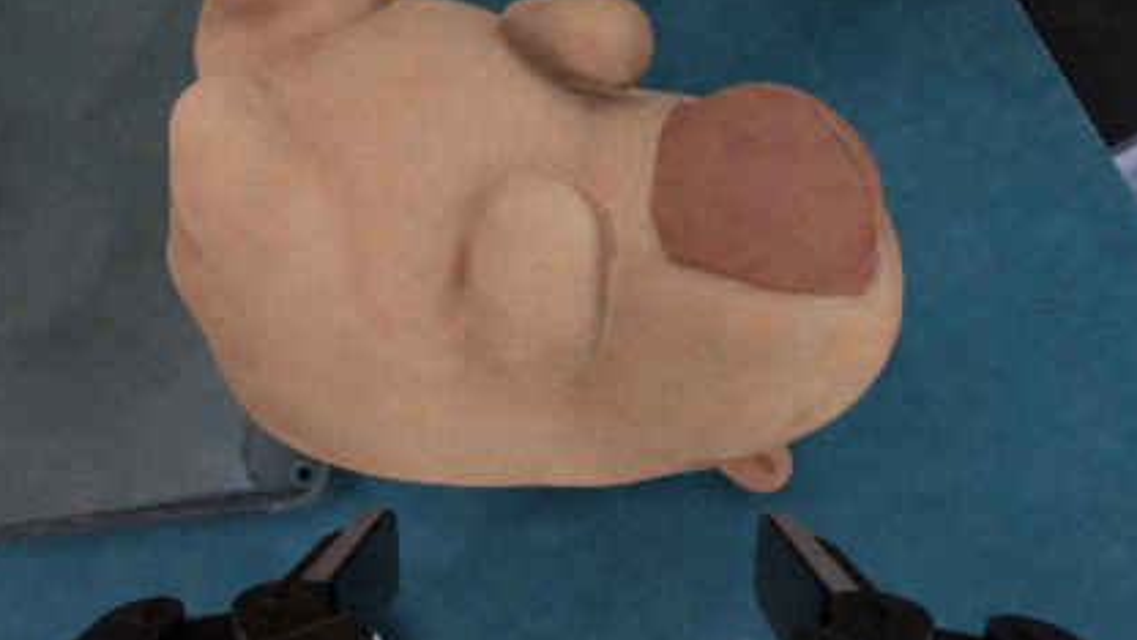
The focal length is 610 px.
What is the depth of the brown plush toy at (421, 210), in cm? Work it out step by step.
Actual size ≈ 17.7 cm
Edges: (169, 129), (885, 361)
Apparent size = √((885 − 169)² + (361 − 129)²) = 753 px
Distance = focal length × actual size ÷ apparent size = 610 × 17.7 ÷ 753 = 14.3 cm
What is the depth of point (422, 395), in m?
0.143
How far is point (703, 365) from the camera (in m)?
0.149
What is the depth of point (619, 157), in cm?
14.2
